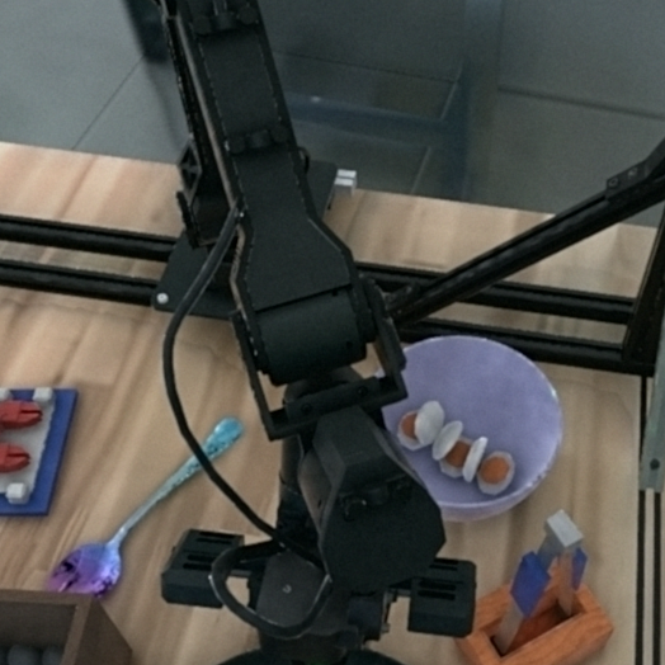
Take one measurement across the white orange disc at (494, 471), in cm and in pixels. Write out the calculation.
Actual span: about 3.9 cm
Endpoints: (468, 454), (509, 482)
Span in the image = sqrt((509 - 468)^2 + (482 - 454)^2) = 50 px
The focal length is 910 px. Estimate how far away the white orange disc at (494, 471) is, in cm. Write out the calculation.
Depth = focal length * actual span / span in the image = 910 * 3.9 / 50 = 71.0 cm
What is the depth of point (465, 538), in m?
0.699
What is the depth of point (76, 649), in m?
0.540
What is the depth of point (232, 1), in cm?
44.6
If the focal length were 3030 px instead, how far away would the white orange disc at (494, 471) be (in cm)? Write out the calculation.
Depth = focal length * actual span / span in the image = 3030 * 3.9 / 50 = 236.3 cm
